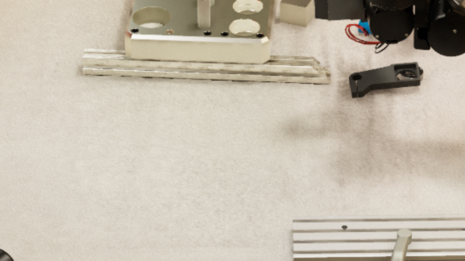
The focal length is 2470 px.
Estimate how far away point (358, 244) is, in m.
2.896
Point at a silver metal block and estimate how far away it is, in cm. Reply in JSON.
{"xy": [303, 5], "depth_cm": 331.6}
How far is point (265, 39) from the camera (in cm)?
318.8
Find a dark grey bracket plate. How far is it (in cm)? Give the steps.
Position in the image: (371, 76)
Edges: (349, 86), (418, 72)
Apparent size = √((418 - 349)² + (86 - 72)²) = 70 px
Actual size ≈ 9.3 cm
Distance = focal length · actual size / apparent size = 2470 · 9.3 / 70 = 328.2 cm
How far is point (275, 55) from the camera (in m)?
3.220
